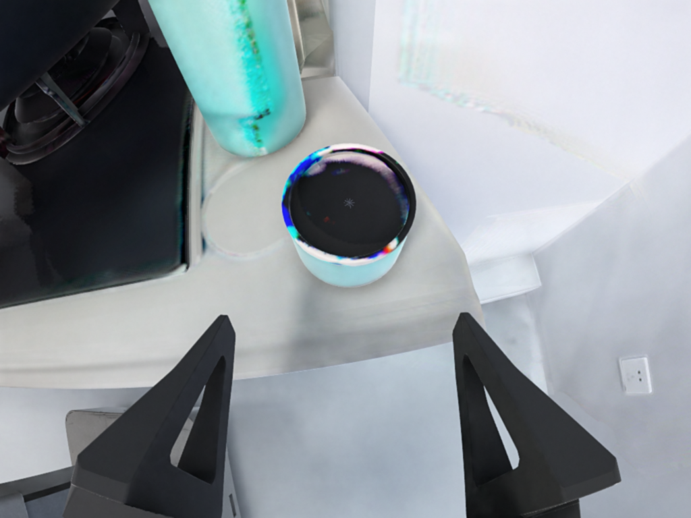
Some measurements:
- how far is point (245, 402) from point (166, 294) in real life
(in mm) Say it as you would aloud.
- nine hundred forty millimetres
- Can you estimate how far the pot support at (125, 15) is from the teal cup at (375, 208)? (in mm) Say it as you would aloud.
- three hundred twenty-six millimetres
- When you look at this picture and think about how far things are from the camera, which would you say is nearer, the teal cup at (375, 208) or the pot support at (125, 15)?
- the teal cup
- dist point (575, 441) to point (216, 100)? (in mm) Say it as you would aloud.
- two hundred eight millimetres
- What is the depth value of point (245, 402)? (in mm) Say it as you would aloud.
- one thousand two millimetres
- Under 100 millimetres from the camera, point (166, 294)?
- nope
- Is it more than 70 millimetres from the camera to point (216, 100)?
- yep
